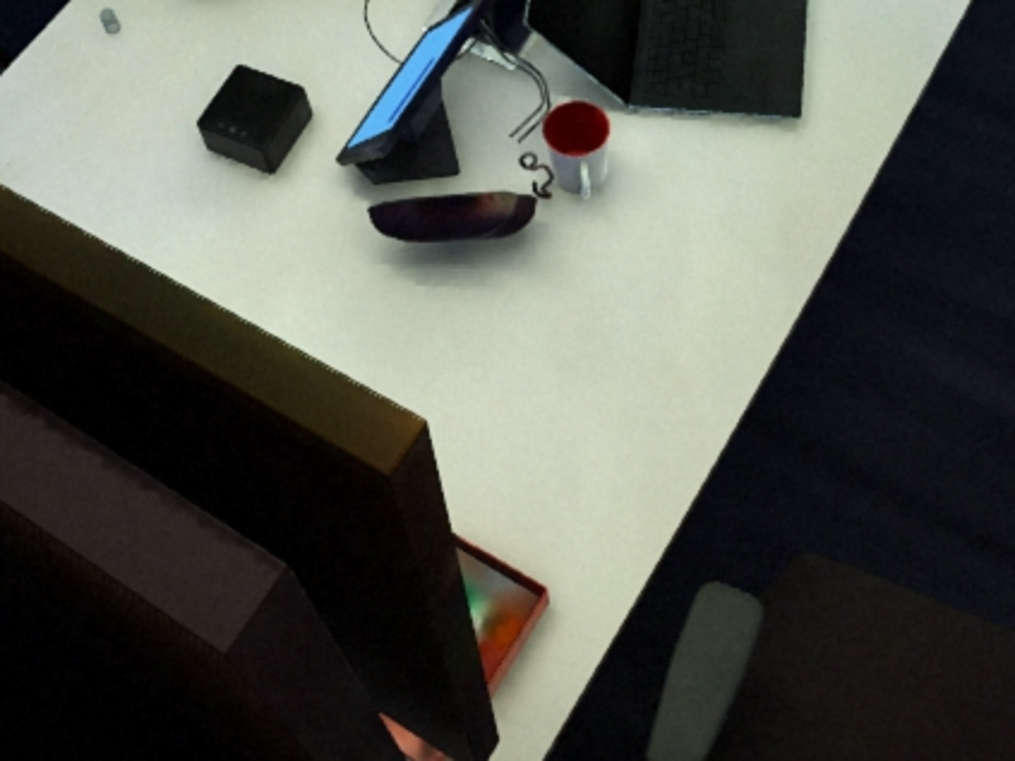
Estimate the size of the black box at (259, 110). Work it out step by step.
Actual span ≈ 13.2 cm
Opposite edges: (229, 158), (280, 79)
Span in the image = sqrt((280 - 229)^2 + (158 - 79)^2) = 94 px
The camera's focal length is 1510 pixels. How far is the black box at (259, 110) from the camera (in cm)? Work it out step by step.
Distance = focal length * actual span / span in the image = 1510 * 13.2 / 94 = 212.0 cm
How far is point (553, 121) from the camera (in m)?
1.998
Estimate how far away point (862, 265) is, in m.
2.749
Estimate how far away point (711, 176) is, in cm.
202.4
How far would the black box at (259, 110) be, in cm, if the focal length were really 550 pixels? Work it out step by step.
Distance = focal length * actual span / span in the image = 550 * 13.2 / 94 = 77.2 cm
